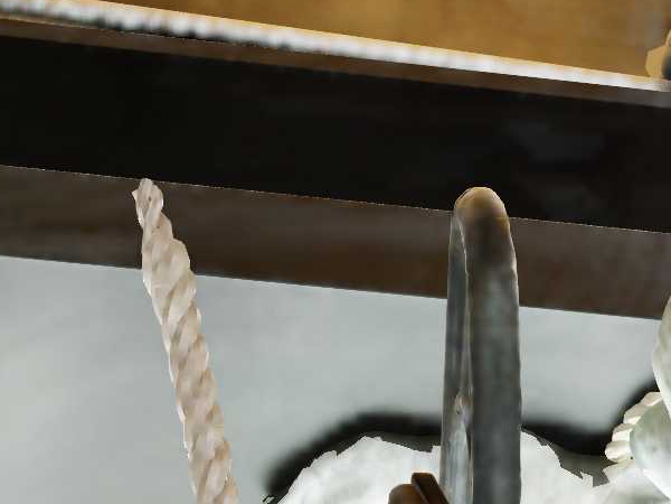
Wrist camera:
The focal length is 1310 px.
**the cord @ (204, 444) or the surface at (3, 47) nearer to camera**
The cord @ (204, 444)

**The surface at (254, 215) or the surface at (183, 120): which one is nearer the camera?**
The surface at (254, 215)

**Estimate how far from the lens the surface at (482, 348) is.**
Approx. 7.0 inches

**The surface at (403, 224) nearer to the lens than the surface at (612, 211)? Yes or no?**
Yes

